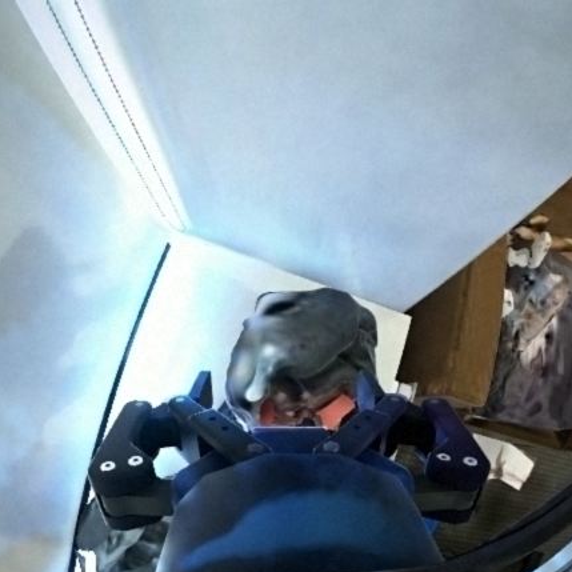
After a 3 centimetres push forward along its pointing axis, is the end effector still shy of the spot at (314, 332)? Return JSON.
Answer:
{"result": true}
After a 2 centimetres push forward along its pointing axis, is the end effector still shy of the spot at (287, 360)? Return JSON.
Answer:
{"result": true}
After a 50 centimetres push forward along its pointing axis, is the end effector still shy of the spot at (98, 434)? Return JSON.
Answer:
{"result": false}
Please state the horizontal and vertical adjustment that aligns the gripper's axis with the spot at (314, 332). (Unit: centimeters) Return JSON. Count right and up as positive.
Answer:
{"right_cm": 2.4, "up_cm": 1.2}
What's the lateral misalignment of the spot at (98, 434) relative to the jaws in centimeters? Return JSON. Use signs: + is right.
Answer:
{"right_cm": -27.5}
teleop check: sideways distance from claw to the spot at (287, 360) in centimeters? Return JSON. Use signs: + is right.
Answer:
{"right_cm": 0.3}
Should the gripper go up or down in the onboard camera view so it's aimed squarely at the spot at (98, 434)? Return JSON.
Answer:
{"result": "down"}
